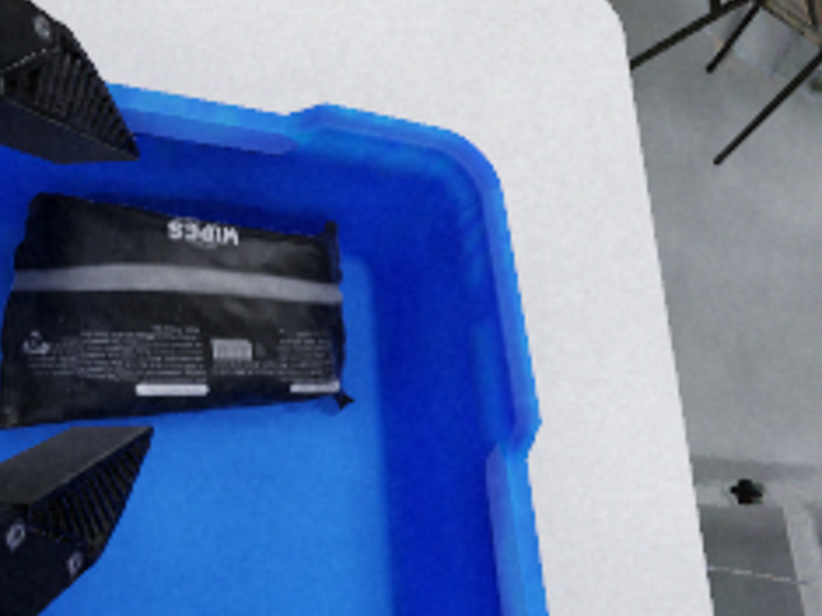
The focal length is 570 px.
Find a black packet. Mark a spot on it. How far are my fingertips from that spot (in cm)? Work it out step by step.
Where the fingertips would meet: at (125, 294), depth ≈ 18.9 cm
Black packet: at (162, 330), depth ≈ 20.1 cm
Ahead = object depth - fingertip depth = 20.1 - 18.9 = 1.2 cm
Right of the fingertips ≈ 0.7 cm
Down from the fingertips ≈ 1.3 cm
Total distance = √(ahead² + right² + down²) = √(1.2² + 0.7² + 1.3²) = 1.9 cm
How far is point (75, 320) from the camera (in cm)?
20.0
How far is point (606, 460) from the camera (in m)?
0.298
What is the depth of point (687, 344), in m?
1.436
